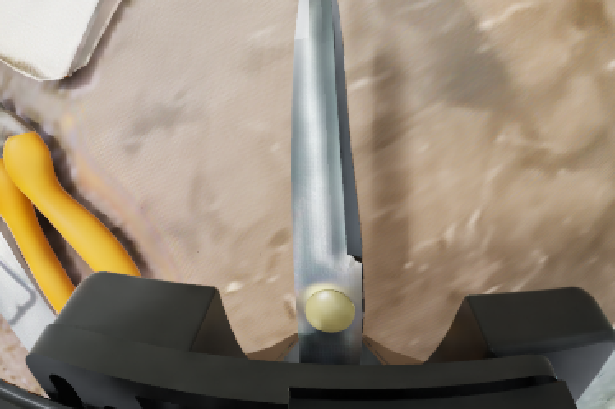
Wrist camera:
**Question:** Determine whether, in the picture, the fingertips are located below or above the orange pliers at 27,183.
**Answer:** Below

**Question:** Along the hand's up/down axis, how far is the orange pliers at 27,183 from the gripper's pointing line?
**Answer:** Up: 51 mm

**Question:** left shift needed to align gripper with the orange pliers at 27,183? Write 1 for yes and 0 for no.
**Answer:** 1

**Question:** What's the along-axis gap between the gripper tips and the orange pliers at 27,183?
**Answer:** Around 34 mm

